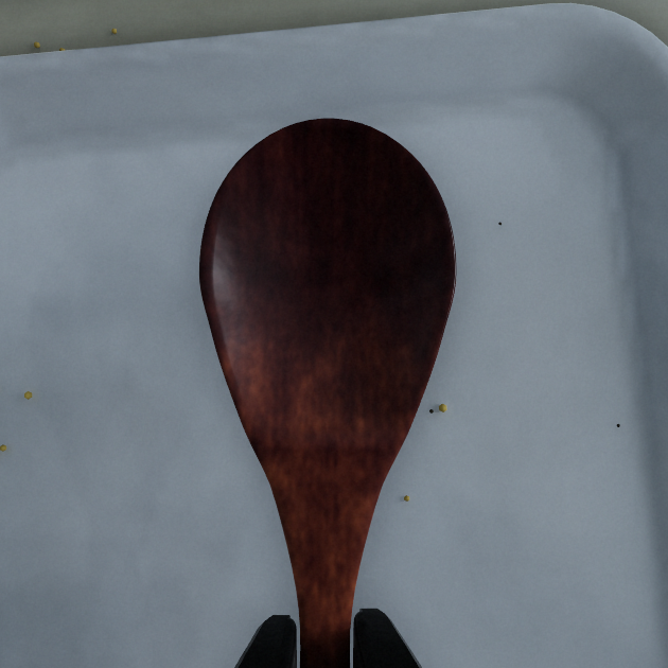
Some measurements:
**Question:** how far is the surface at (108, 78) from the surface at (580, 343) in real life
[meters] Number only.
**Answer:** 0.132

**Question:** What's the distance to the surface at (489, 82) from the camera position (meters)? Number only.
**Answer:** 0.131

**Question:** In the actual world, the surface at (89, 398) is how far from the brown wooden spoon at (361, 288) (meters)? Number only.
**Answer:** 0.077

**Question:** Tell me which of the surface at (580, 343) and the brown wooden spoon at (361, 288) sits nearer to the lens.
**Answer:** brown wooden spoon at (361, 288)

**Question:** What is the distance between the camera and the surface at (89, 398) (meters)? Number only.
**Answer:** 0.125

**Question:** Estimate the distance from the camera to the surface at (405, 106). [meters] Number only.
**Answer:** 0.132

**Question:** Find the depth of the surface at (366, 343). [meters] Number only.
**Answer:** 0.091

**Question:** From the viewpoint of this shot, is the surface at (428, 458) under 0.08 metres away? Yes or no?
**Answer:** no

